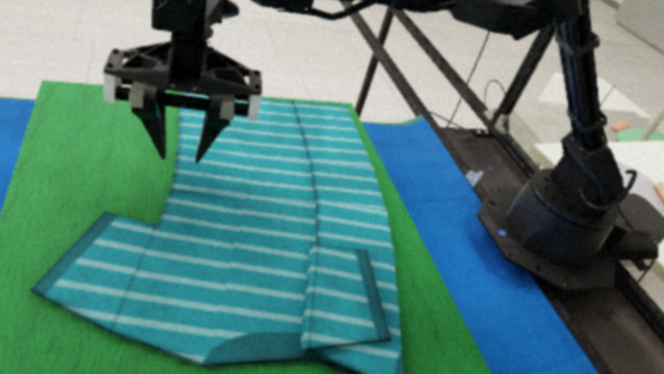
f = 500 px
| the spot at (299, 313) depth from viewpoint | 46.7 cm |
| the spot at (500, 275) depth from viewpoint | 71.5 cm |
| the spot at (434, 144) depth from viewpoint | 92.4 cm |
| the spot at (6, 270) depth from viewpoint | 42.9 cm |
